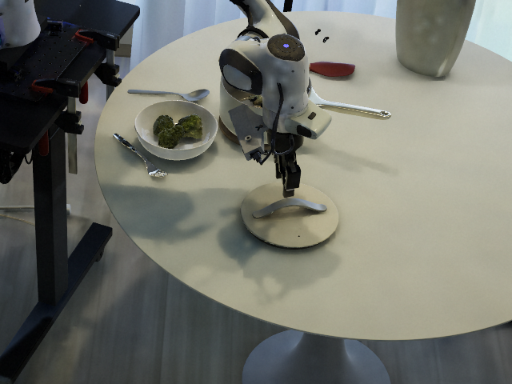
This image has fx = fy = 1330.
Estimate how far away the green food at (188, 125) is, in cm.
291.3
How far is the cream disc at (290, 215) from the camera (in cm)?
274.1
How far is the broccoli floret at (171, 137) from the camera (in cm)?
289.7
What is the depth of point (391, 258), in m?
2.67
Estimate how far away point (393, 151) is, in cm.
293.8
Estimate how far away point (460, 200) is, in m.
2.83
